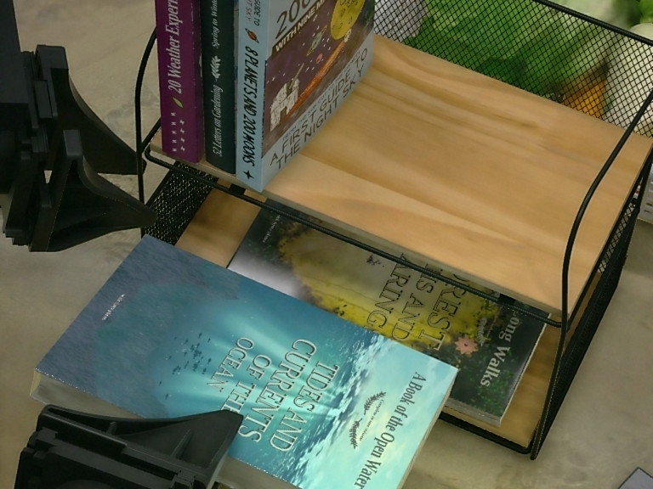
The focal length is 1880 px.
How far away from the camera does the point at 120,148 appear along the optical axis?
1222mm

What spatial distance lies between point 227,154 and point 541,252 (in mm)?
202

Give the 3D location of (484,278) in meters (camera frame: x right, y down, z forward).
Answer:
(0.095, 0.021, 1.135)

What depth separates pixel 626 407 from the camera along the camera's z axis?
128.2 cm

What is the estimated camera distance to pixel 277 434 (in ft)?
3.532

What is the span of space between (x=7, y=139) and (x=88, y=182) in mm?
55

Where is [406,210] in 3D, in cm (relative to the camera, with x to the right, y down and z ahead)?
(5.0, -2.1, 116.3)

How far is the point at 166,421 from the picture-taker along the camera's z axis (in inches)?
41.48

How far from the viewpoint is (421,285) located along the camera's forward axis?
4.256ft

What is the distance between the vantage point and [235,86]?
1.106 metres

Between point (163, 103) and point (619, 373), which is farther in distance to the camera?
point (619, 373)

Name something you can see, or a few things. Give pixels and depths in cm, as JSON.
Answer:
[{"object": "wooden shelf", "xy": [533, 222], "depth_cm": 116.1}]

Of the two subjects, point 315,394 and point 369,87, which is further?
point 369,87

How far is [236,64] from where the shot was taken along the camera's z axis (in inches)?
42.93

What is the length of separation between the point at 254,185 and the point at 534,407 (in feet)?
0.834

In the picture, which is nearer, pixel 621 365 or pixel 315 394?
pixel 315 394

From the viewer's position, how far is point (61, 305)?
1.312 meters

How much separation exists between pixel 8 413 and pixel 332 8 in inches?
14.36
